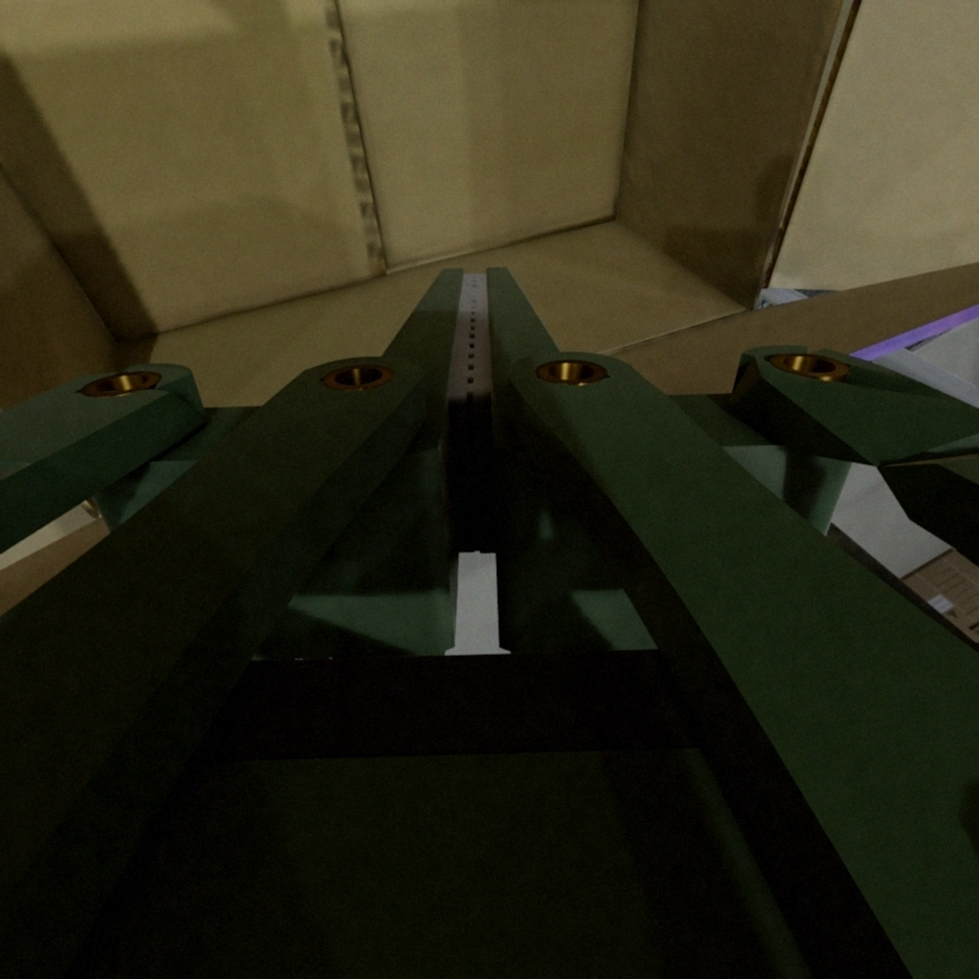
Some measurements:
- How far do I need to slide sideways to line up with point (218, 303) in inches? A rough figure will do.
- 6 inches to the left
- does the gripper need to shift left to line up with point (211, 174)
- yes
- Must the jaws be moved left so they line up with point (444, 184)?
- yes
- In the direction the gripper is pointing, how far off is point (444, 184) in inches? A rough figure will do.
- 11 inches
